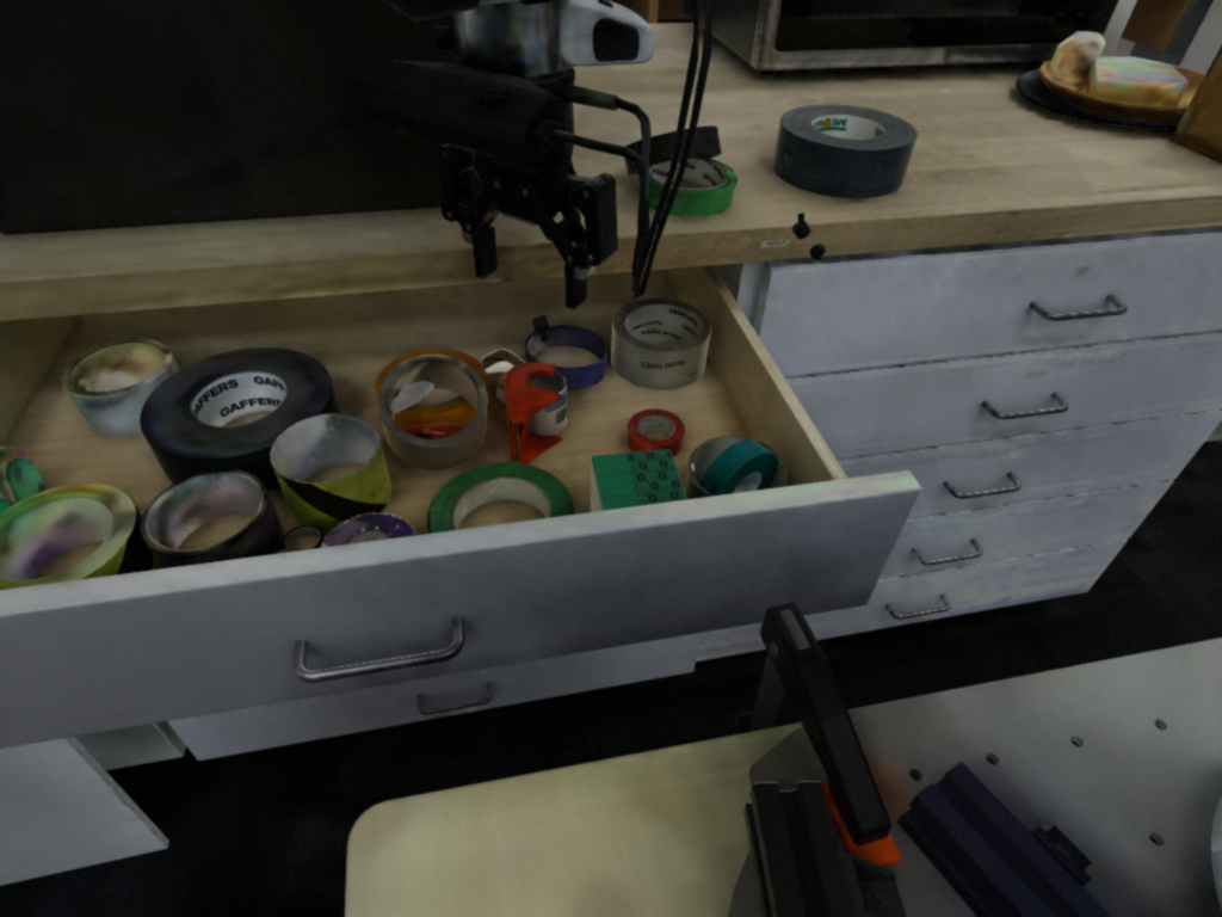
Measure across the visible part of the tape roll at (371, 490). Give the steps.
Real size ≈ 8.3 cm
Edge pixels: (281, 489), (382, 449)
Size in the image = √((382 - 281)² + (489 - 449)²) = 109 px
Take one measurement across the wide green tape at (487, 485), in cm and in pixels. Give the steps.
Real size ≈ 10.9 cm
Edge pixels: (430, 502), (563, 484)
Size in the image = √((563 - 430)² + (502 - 484)²) = 134 px
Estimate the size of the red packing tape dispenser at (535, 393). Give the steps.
Real size ≈ 8.7 cm
Edge pixels: (533, 361), (540, 453)
Size in the image = √((540 - 533)² + (453 - 361)²) = 92 px
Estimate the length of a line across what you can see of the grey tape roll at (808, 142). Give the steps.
Real size ≈ 13.5 cm
Edge pixels: (776, 140), (909, 162)
Size in the image = √((909 - 776)² + (162 - 140)²) = 135 px
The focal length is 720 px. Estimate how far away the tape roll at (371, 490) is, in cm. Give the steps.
Depth = focal length · real size / size in the image = 720 · 8.3 / 109 = 54.8 cm
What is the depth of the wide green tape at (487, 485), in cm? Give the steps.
Depth = focal length · real size / size in the image = 720 · 10.9 / 134 = 58.6 cm
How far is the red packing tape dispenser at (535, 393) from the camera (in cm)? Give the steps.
Depth = focal length · real size / size in the image = 720 · 8.7 / 92 = 68.1 cm
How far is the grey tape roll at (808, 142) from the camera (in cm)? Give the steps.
Depth = focal length · real size / size in the image = 720 · 13.5 / 135 = 72.0 cm
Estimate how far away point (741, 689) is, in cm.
129.5
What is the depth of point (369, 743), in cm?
120.2
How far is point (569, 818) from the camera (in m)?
0.281
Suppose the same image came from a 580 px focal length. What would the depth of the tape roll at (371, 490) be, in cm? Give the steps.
Depth = focal length · real size / size in the image = 580 · 8.3 / 109 = 44.2 cm
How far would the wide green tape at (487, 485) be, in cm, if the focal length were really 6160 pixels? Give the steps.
Depth = focal length · real size / size in the image = 6160 · 10.9 / 134 = 501.1 cm
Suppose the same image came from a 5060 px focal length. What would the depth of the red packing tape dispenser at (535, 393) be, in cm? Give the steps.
Depth = focal length · real size / size in the image = 5060 · 8.7 / 92 = 478.5 cm
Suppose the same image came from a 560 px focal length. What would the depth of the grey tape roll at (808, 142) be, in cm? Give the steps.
Depth = focal length · real size / size in the image = 560 · 13.5 / 135 = 56.0 cm
